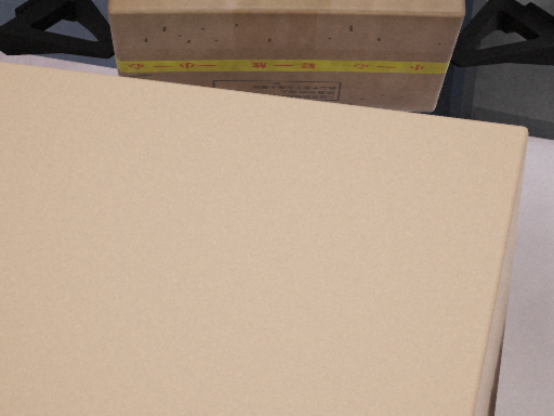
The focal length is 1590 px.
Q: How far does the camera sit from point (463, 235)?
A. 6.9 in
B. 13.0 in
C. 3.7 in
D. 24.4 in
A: D
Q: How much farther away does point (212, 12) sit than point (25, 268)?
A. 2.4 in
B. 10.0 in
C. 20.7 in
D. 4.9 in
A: B
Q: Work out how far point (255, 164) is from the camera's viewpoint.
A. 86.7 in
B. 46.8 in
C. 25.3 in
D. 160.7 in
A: C
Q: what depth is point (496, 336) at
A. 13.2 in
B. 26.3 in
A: B
